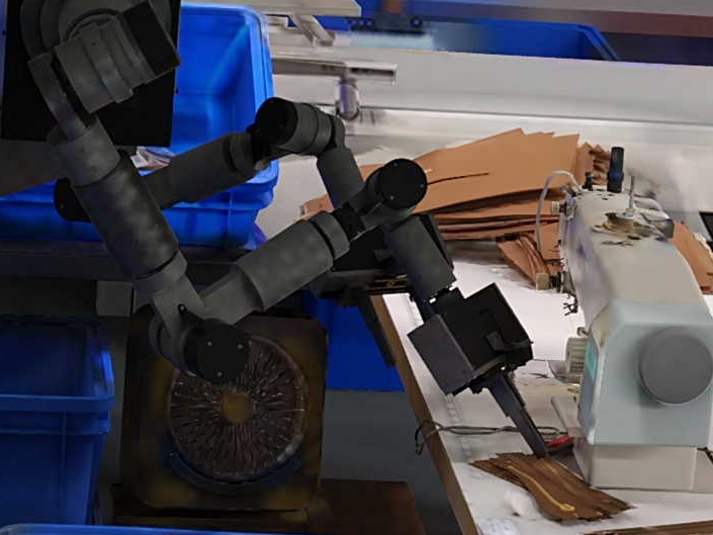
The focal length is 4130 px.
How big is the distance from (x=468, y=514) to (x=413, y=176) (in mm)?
362

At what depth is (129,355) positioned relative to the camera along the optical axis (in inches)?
214.85

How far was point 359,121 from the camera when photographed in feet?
18.481

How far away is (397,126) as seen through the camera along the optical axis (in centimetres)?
563.8

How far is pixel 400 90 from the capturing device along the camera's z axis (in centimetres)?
578.0

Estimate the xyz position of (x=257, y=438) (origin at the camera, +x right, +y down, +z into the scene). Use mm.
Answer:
(-132, 227, 5498)

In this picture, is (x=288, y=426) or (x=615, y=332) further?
(x=288, y=426)

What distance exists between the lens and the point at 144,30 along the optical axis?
405.8cm

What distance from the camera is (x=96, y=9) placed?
4.148 m

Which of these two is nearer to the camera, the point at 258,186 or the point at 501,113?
the point at 258,186

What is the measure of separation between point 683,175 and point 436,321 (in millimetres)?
1378

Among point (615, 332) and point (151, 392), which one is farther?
point (151, 392)

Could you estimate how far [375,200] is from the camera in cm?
429.3

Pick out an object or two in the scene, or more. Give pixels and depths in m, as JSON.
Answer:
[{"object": "brown zipper", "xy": [609, 504], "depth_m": 4.229}]

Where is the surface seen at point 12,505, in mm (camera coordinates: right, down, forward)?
(-421, 291, 5067)

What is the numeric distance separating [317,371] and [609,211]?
0.964 metres

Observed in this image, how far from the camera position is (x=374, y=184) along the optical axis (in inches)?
169.77

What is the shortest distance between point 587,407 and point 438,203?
3.206ft
